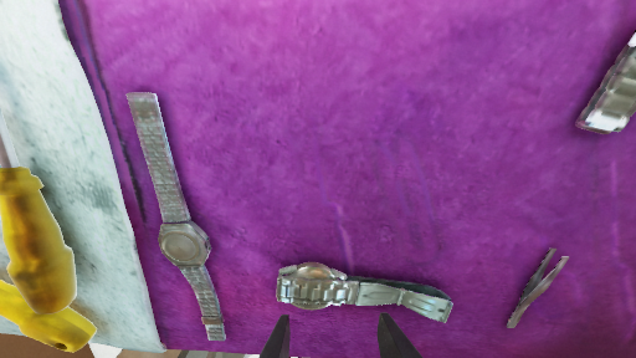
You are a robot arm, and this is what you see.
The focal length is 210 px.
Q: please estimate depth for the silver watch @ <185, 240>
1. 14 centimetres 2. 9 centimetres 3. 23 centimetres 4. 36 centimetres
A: 1.
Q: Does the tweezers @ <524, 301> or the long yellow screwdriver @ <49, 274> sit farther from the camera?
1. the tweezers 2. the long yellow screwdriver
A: 1.
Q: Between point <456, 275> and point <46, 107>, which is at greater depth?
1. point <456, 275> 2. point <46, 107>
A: 1.
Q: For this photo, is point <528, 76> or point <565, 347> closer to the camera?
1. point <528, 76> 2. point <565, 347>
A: 1.
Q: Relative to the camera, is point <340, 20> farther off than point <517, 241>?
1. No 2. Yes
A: 1.
